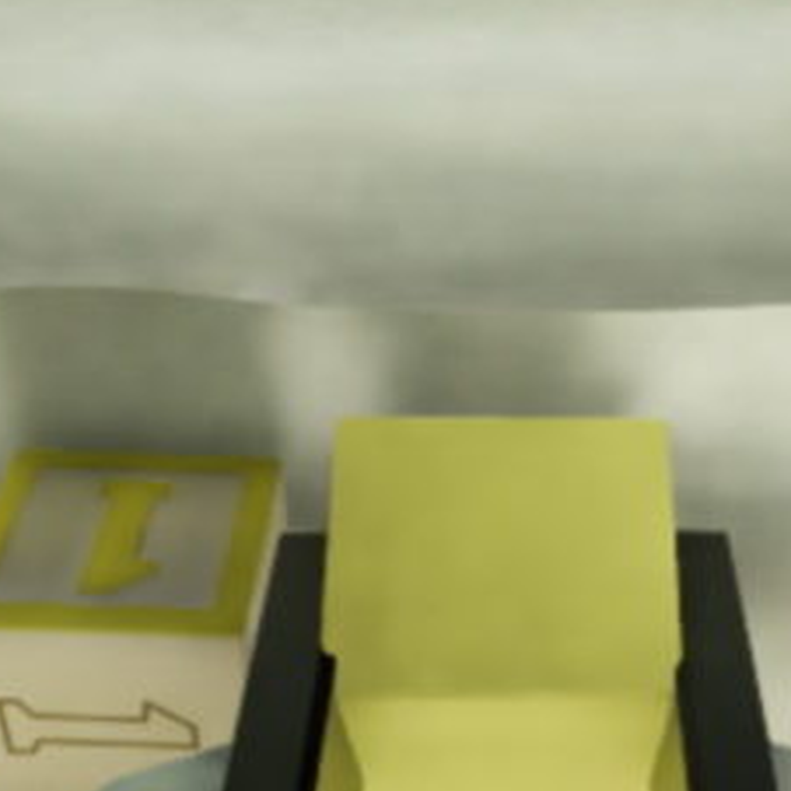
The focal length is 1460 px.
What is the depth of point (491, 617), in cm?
11.9
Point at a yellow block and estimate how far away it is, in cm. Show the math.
Pixel: (533, 582)
Endpoints: (322, 647), (682, 647)
Size in pixels = 682 - 322 = 360 px
Actual size ~ 2.9 cm
Depth = focal length * actual size / size in pixels = 1460 * 2.9 / 360 = 11.8 cm
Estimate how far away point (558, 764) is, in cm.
13.0
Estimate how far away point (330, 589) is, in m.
0.120
